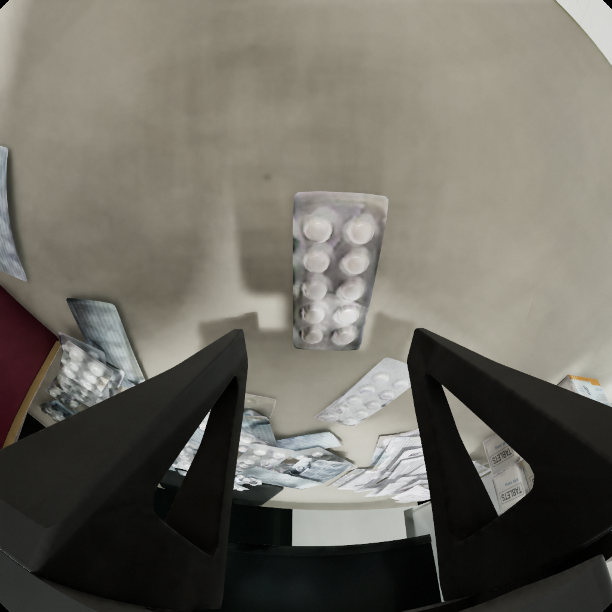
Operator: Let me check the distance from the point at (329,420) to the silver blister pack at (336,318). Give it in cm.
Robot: 9.6 centimeters
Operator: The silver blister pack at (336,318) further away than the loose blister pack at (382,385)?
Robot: nope
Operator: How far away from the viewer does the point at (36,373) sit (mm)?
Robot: 121 millimeters
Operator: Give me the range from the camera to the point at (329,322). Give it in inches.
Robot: 5.3 inches
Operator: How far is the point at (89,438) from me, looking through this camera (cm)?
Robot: 2.7 centimeters
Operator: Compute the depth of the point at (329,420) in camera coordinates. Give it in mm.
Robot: 193 millimeters
